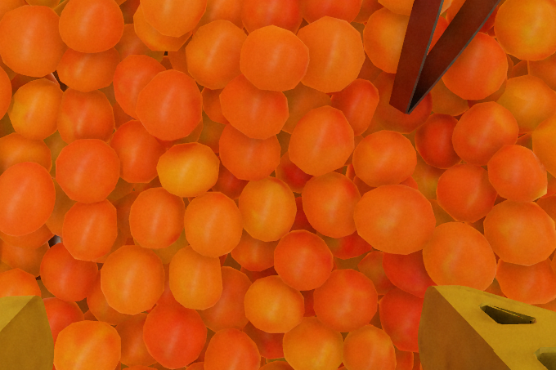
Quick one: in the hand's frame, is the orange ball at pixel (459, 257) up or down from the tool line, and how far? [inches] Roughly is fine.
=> down 4
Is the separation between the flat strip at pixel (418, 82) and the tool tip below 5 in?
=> No.
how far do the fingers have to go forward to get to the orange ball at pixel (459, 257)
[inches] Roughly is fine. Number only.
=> 5
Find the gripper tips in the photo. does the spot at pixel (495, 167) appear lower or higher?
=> Higher.
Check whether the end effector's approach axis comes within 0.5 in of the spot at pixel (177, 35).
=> No.
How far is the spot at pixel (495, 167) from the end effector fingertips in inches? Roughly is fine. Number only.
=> 8
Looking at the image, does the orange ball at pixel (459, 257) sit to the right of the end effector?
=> Yes.
